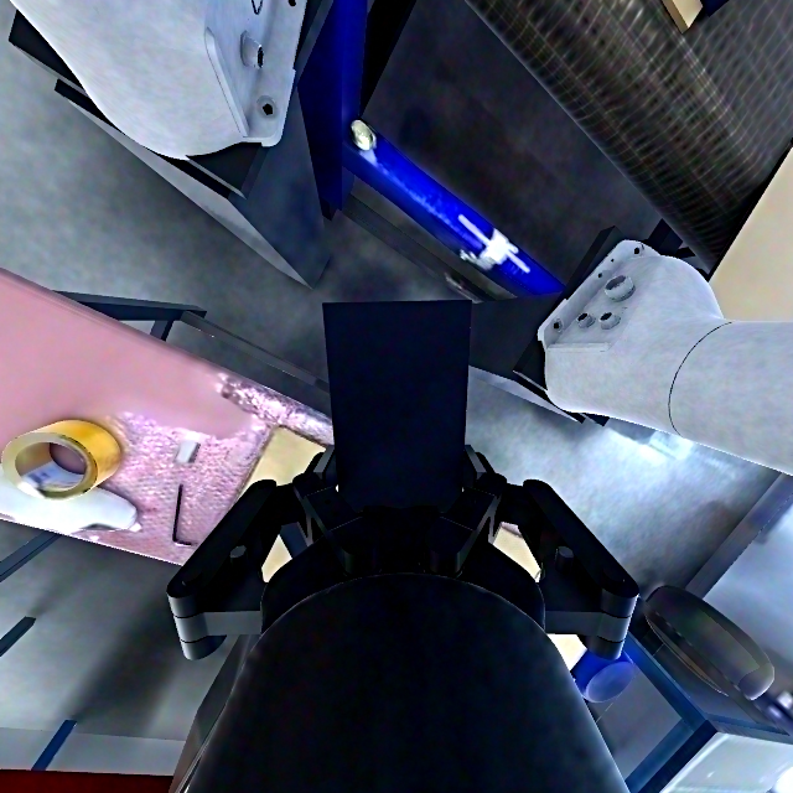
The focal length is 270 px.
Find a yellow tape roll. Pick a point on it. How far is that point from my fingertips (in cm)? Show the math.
Where the fingertips would meet: pixel (399, 458), depth: about 18.2 cm
Yellow tape roll: pixel (91, 442), depth: about 39.1 cm
Ahead = object depth - fingertip depth = 39.1 - 18.2 = 20.9 cm
Right of the fingertips: about -43.9 cm
Down from the fingertips: about 2.7 cm
Total distance = sqrt(ahead^2 + right^2 + down^2) = sqrt(20.9^2 + (-43.9)^2 + 2.7^2) = 48.7 cm
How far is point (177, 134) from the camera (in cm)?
22.0
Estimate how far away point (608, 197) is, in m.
1.165
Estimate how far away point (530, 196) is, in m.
1.105
